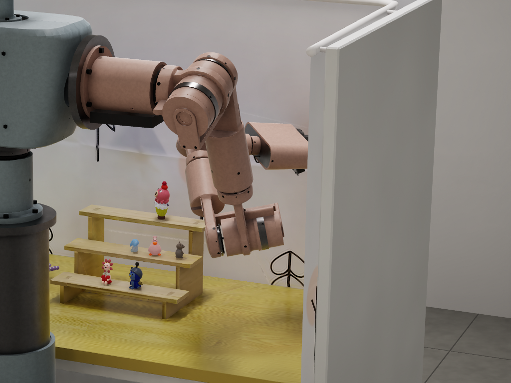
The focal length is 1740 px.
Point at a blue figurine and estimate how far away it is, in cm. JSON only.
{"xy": [137, 272], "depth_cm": 360.8}
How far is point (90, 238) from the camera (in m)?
3.758
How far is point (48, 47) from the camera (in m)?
2.984
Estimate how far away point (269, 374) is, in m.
3.298
